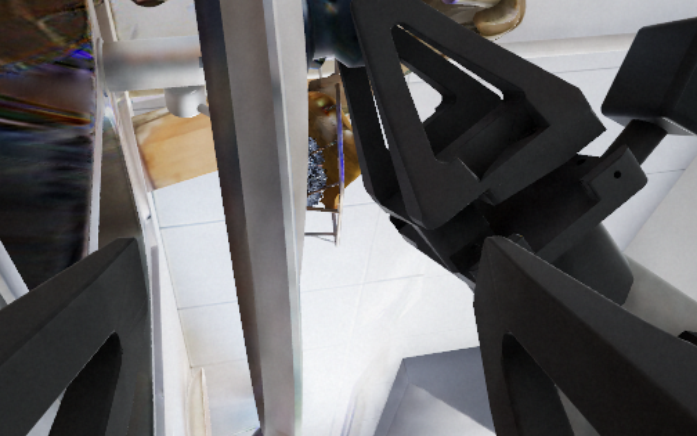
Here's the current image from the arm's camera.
I want to know how far point <439, 242> is from the camera. Answer: 8.6 inches
I want to know how far point <213, 72> is from the camera. Answer: 13.5 inches
I want to know how far point <486, 402> is from the camera. Answer: 59.7 inches
